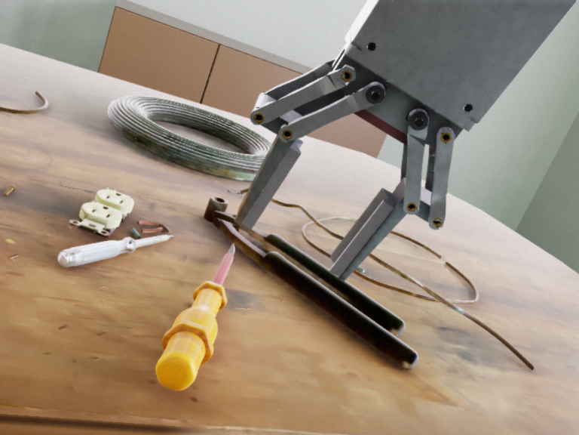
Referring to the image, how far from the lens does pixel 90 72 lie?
1.08 metres

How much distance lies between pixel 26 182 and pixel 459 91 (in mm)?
410

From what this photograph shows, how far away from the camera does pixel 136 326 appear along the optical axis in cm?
40.8

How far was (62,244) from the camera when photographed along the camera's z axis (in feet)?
1.56

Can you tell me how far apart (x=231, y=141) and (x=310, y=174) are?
13.8 centimetres

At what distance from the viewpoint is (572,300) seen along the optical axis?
0.86 metres

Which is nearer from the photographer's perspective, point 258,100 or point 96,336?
point 258,100

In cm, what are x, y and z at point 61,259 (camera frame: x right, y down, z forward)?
(-16.6, 3.0, 43.8)

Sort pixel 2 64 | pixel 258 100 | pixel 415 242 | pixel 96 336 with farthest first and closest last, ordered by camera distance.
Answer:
1. pixel 2 64
2. pixel 415 242
3. pixel 96 336
4. pixel 258 100

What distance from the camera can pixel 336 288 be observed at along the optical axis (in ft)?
1.84

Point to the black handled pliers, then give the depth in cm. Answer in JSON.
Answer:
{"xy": [381, 330], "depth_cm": 50.1}

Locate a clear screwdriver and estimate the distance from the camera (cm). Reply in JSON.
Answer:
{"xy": [106, 248], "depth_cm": 47.1}

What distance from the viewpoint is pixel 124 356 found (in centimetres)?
37.5

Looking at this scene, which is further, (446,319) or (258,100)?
(446,319)

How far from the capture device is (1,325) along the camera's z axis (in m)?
0.36

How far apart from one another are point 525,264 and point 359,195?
0.28m

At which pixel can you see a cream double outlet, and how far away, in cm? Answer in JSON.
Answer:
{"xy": [96, 211], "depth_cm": 51.2}

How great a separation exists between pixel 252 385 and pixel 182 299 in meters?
0.10

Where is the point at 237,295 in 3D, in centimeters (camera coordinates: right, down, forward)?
(-4.3, 6.5, 50.2)

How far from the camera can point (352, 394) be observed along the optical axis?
16.86 inches

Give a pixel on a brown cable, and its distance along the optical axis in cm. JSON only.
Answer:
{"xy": [457, 309], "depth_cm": 57.6}
